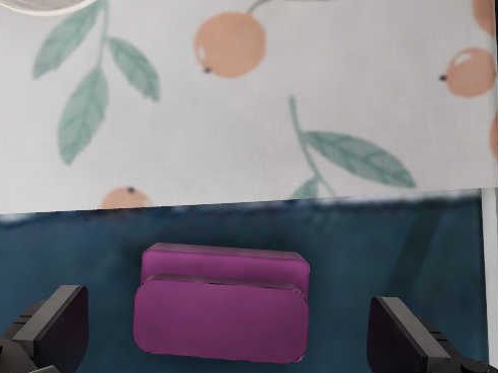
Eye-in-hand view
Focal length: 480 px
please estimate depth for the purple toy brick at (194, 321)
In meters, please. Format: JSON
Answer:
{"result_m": 0.160}
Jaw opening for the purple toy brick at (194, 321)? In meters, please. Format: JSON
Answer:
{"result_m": 0.041}
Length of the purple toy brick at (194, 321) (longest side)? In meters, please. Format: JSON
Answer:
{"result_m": 0.058}
